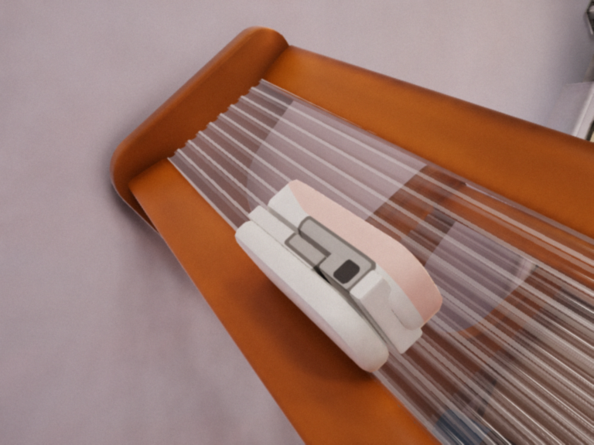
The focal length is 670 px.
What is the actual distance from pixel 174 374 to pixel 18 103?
0.154m

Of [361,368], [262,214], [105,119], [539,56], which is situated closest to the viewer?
[361,368]

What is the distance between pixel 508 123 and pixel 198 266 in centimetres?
11.1

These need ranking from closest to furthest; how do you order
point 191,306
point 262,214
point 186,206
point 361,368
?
point 361,368, point 262,214, point 186,206, point 191,306

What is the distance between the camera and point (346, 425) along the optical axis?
6.02 inches

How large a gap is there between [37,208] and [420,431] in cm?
21.0

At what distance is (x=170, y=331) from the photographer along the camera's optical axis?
0.345m

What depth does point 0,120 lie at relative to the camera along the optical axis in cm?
27.9

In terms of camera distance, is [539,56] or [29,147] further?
[539,56]

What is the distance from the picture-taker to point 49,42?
0.294 metres

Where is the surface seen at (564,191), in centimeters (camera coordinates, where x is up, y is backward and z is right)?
(0.8, -16.7, 6.7)

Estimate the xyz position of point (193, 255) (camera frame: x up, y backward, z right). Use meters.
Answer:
(-0.012, -0.236, -0.037)

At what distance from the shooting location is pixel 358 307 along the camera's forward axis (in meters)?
0.154

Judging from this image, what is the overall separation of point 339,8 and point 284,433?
272mm

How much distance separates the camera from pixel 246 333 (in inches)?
7.57

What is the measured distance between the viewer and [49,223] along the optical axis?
0.296 meters

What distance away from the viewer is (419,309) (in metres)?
0.154

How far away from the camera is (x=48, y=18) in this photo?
29.3 centimetres

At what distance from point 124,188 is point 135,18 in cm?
8.5

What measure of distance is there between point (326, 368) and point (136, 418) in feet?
0.637

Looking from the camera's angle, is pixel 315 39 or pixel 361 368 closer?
pixel 361 368

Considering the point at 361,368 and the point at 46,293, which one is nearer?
the point at 361,368

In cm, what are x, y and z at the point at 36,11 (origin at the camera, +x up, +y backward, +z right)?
(9.2, -28.9, -11.3)
